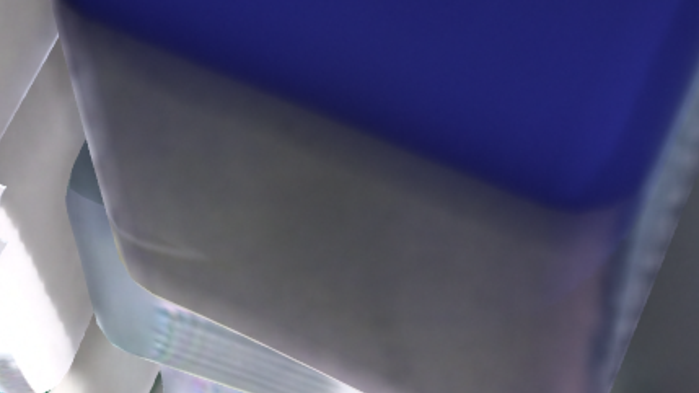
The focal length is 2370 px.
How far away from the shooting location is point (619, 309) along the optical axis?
37.4 cm

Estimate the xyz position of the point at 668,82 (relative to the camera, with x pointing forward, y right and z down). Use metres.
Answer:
(0.328, 0.044, -0.016)

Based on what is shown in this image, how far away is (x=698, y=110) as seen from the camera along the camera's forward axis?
368 mm

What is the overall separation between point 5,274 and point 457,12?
0.156 m

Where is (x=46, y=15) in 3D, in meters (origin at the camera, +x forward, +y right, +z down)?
(0.423, -0.054, -0.032)

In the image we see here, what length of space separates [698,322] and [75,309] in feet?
0.437

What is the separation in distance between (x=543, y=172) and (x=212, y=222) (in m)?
0.083

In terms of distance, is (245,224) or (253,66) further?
(245,224)

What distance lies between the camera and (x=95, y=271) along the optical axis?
486 mm

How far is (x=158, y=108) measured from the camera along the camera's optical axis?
0.358 meters

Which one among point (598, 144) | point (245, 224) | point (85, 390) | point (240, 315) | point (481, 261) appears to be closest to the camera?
point (598, 144)

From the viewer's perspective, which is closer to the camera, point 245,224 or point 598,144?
point 598,144

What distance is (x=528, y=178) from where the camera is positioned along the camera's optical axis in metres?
0.325

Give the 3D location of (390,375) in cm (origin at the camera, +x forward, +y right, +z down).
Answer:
(41.5, 0.7, 3.1)

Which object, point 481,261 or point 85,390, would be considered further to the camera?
point 85,390

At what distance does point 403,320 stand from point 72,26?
0.079 meters

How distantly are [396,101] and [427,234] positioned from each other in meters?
0.033

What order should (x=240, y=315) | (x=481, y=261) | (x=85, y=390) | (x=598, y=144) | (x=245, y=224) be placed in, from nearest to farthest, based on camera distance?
(x=598, y=144) → (x=481, y=261) → (x=245, y=224) → (x=240, y=315) → (x=85, y=390)

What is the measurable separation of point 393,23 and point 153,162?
6.6 centimetres

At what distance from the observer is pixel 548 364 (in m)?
0.379

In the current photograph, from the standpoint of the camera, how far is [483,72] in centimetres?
32.4

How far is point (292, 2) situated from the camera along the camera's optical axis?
1.079ft

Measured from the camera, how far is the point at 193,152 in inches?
14.45
